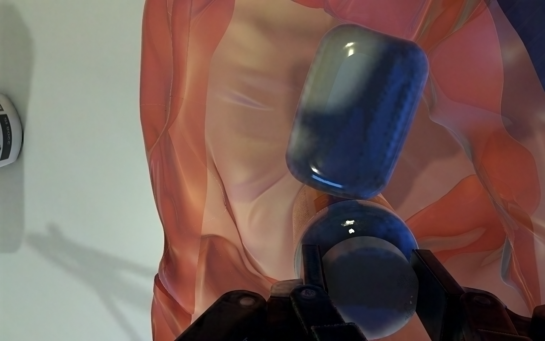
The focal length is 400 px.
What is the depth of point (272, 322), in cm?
11.5
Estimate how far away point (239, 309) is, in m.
0.111
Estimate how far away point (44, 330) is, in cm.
27.6
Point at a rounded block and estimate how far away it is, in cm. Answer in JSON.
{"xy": [330, 144], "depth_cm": 14.2}
